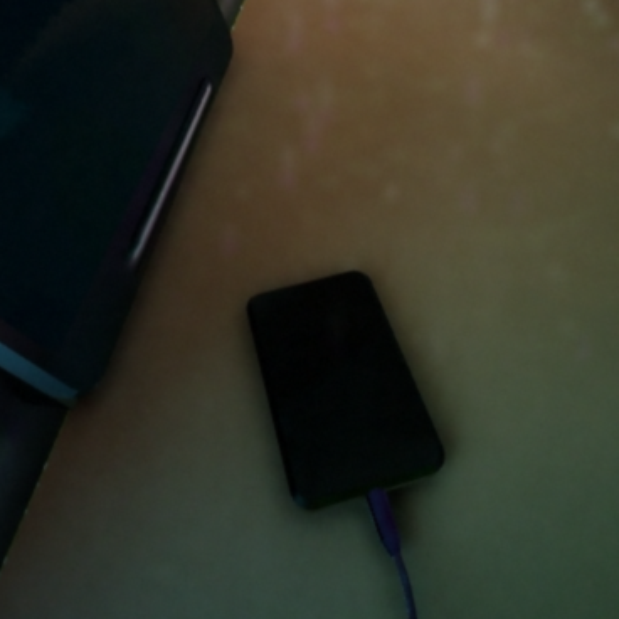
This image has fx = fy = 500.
Depth reading at the black rectangular slab at (347, 377)?
0.234 metres

Which of pixel (199, 426) and pixel (451, 283) is at the greater distance from the camera?
pixel (451, 283)

Tell me the distance from the viewpoint to pixel (202, 315).
0.268 metres

Am I right that pixel (557, 406) is closer to the camera than pixel (246, 597), or not?
no

How far off is pixel (500, 369) from whoever took this picture?
0.248 metres

How far does pixel (360, 423) lie from the point of view of this shot?
0.223 metres

How far is the black rectangular slab at (347, 377) to pixel (557, 406)?
0.097 metres

